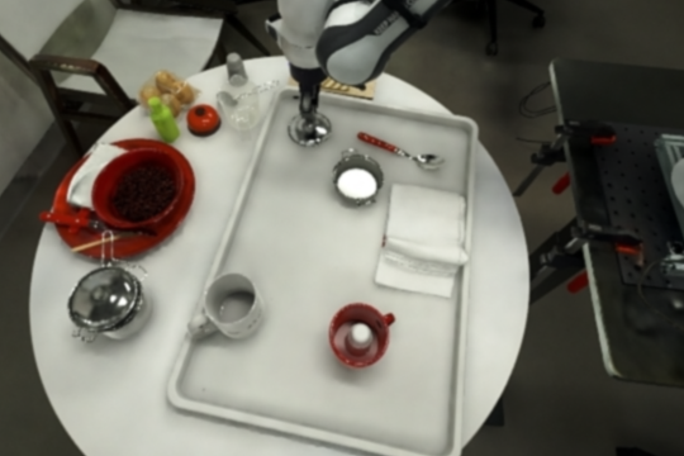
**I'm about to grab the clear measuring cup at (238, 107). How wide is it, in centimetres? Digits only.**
7.8

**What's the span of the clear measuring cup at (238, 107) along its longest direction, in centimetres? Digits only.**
11.1

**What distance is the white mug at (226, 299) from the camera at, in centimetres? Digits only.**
77.1

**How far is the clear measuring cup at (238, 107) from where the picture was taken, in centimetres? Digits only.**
99.6

